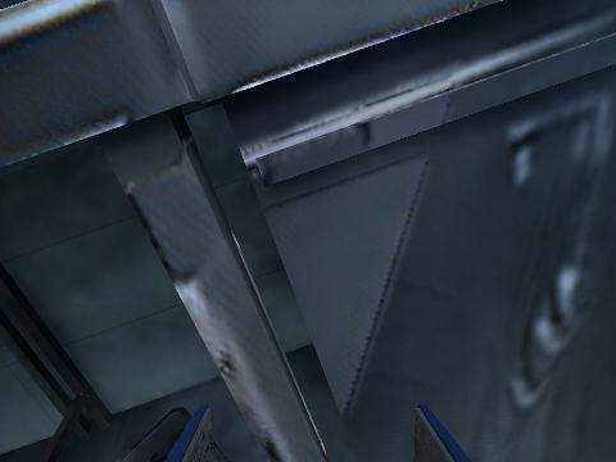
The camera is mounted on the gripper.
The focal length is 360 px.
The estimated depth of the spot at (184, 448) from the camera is 12.5 cm.
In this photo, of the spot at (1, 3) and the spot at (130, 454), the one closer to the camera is the spot at (1, 3).
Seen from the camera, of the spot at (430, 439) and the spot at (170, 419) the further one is the spot at (170, 419).
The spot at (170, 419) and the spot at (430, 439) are 75.3 cm apart.
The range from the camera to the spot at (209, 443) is 14.9 cm.
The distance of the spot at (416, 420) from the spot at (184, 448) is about 9.5 cm.
